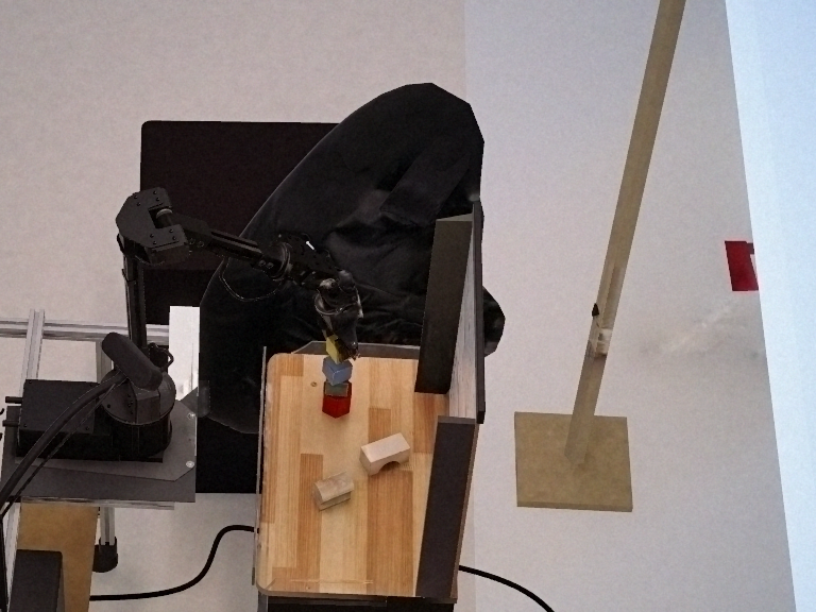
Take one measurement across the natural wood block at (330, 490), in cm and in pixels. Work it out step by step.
Actual size ≈ 5.7 cm
Opposite edges: (313, 498), (353, 482)
Apparent size = √((353 - 313)² + (498 - 482)²) = 43 px
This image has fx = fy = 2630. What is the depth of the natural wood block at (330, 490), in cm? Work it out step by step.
Depth = focal length · actual size / apparent size = 2630 · 5.7 / 43 = 348.6 cm
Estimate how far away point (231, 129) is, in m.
3.906
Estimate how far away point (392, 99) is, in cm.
393.4
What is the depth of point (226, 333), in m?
3.763
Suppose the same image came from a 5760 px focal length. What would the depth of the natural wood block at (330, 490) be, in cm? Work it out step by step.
Depth = focal length · actual size / apparent size = 5760 · 5.7 / 43 = 763.5 cm
